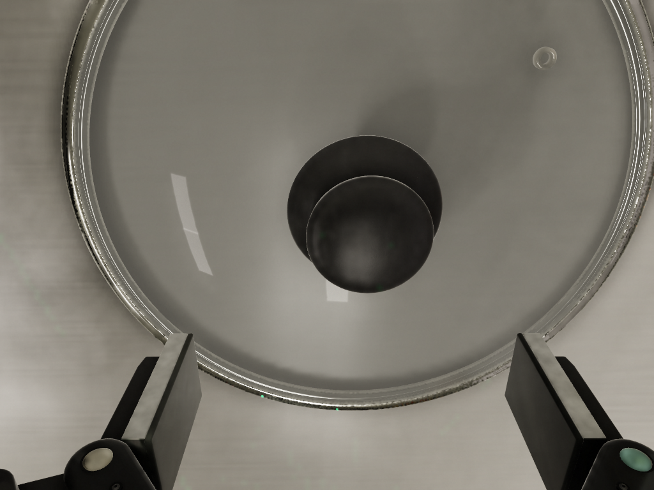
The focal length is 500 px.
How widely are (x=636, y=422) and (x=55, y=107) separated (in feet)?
1.097

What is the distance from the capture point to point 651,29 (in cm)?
18.2

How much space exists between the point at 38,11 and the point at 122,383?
0.180m

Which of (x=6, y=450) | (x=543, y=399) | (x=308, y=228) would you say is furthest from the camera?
(x=6, y=450)

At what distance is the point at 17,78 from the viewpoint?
197 mm

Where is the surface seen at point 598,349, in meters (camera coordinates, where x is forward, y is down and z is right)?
(0.259, 0.054, 0.141)

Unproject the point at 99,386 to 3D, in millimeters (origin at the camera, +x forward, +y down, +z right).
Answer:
(267, 76, -121)

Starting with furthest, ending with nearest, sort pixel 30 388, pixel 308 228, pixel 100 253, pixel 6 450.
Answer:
pixel 6 450
pixel 30 388
pixel 100 253
pixel 308 228

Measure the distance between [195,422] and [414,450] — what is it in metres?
0.126

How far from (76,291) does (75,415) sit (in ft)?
0.267

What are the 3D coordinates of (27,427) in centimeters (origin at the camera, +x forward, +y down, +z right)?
(28.0, 10.2, -16.8)

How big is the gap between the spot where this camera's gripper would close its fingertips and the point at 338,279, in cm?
2.8

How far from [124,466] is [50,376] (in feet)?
0.676

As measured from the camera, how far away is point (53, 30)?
0.190 meters

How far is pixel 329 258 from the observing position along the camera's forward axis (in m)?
0.169

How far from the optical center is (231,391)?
0.269 m

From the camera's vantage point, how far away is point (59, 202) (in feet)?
0.723

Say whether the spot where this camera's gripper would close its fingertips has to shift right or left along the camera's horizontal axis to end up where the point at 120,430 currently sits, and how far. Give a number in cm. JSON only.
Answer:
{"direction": "left", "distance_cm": 5.2}

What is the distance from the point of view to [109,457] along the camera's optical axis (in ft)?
0.304

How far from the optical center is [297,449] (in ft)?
0.949

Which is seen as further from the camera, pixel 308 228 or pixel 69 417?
pixel 69 417

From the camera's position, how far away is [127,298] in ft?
0.755

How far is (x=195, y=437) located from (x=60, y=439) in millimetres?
76

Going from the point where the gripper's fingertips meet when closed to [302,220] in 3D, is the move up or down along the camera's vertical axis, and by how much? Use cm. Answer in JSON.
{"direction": "up", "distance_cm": 3.6}

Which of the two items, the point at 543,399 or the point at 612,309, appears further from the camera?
the point at 612,309

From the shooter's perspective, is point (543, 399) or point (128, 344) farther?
point (128, 344)

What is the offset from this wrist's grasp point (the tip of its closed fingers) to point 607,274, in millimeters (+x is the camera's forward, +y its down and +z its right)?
(77, -13, 120)
